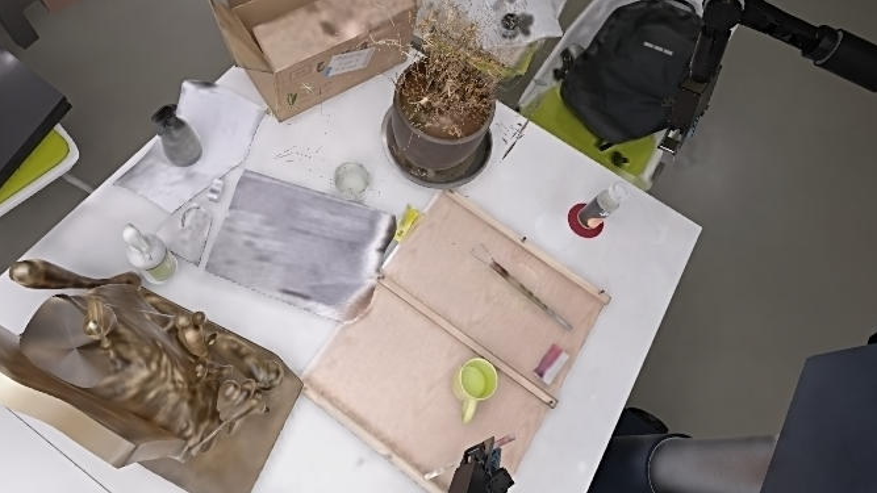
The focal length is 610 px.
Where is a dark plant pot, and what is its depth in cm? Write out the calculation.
Pixel: (435, 138)
Edges: (408, 67), (495, 112)
Apparent size = √((495 − 408)² + (112 − 67)²) = 98 px
Actual size ≈ 22.0 cm
Distance = focal length × actual size ÷ apparent size = 610 × 22.0 ÷ 98 = 136.9 cm
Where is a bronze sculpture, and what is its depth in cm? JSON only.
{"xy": [154, 364], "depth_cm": 102.3}
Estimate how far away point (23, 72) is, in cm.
161.2
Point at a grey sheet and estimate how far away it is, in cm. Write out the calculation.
Pixel: (320, 237)
Edges: (224, 217), (378, 273)
Apparent size = √((378 − 224)² + (273 − 217)²) = 164 px
Actual size ≈ 36.2 cm
Distance = focal length × actual size ÷ apparent size = 610 × 36.2 ÷ 164 = 134.6 cm
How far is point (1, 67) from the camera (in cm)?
159.2
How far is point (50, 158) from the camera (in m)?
1.643
